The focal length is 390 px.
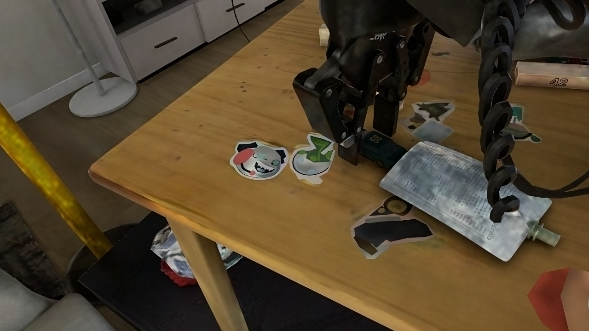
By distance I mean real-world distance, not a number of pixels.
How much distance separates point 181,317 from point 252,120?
0.602m

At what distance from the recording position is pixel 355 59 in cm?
26.1

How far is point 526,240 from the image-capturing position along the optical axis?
0.912 feet

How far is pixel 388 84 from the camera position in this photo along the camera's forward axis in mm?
323

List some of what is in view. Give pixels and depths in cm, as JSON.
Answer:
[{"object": "wooden block", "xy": [549, 78], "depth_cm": 39.5}]

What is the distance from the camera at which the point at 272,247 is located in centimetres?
30.0

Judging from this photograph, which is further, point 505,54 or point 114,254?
point 114,254

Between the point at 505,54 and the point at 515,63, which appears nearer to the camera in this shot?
the point at 505,54

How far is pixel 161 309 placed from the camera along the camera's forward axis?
86.5cm

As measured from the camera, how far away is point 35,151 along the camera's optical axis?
3.586 ft

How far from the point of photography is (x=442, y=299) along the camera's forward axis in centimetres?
25.4

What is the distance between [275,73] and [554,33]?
0.975 ft

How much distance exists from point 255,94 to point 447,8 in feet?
1.024

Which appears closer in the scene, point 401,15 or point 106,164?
point 401,15

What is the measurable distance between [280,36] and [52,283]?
1.369 m

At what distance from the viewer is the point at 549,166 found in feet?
1.068

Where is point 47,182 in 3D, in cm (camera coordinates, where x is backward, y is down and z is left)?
(-114.0, 5.0, 72.2)

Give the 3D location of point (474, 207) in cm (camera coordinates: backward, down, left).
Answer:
(-29.0, 3.1, -13.4)
